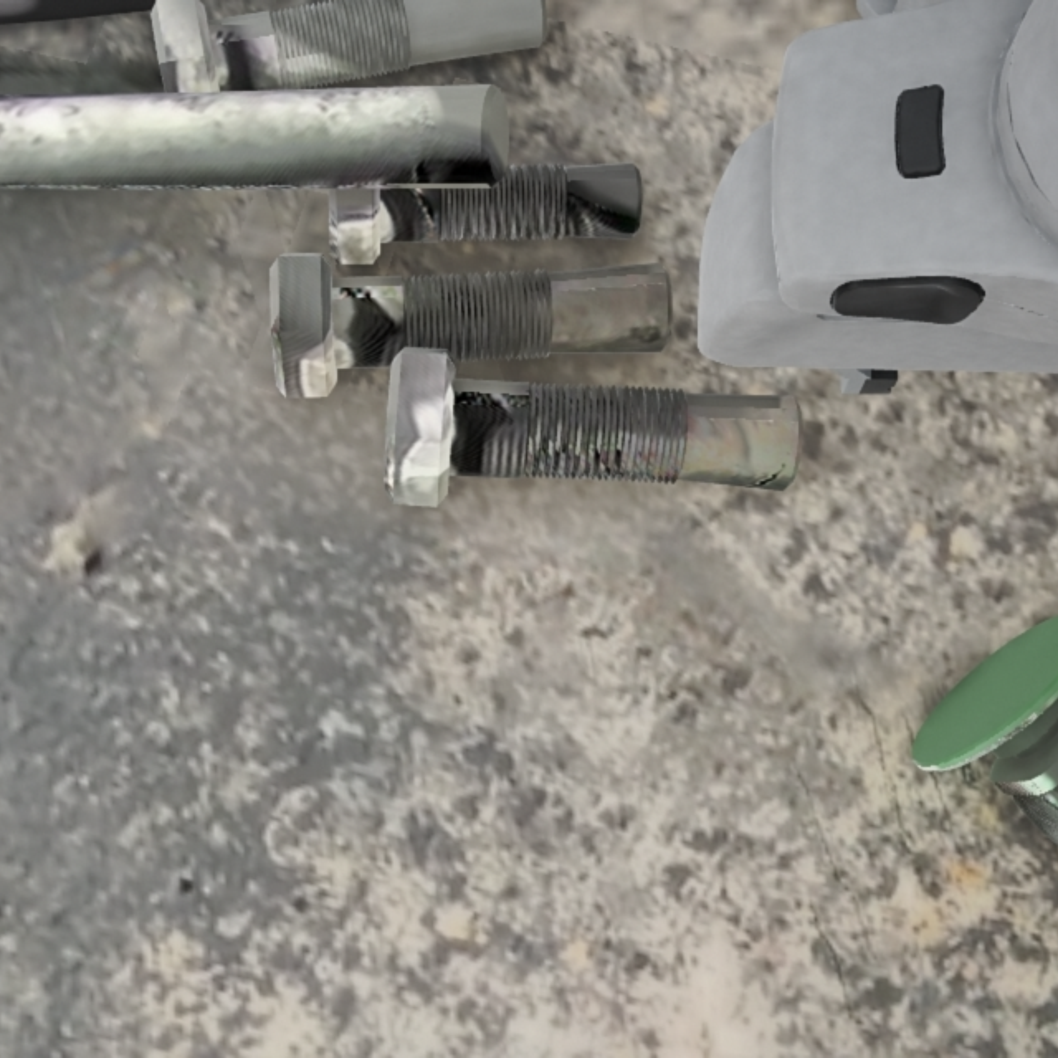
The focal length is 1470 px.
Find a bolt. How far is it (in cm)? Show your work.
Location: (359, 233)
Edges: (329, 224), (642, 194)
Size in the image = √((642 − 329)² + (224 − 194)²) = 314 px
Actual size ≈ 16.3 cm
Distance = focal length × actual size / size in the image = 1470 × 16.3 / 314 = 76.3 cm
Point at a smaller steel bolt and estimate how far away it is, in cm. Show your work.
Location: (635, 422)
Edges: (387, 423), (799, 458)
Size in the image = √((799 − 387)² + (458 − 423)²) = 413 px
Actual size ≈ 20.0 cm
Distance = focal length × actual size / size in the image = 1470 × 20.0 / 413 = 71.2 cm
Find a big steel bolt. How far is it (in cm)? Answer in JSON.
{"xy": [60, 141], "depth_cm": 73.3}
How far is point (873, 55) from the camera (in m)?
0.328
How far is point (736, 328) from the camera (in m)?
0.376
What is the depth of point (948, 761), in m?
0.634
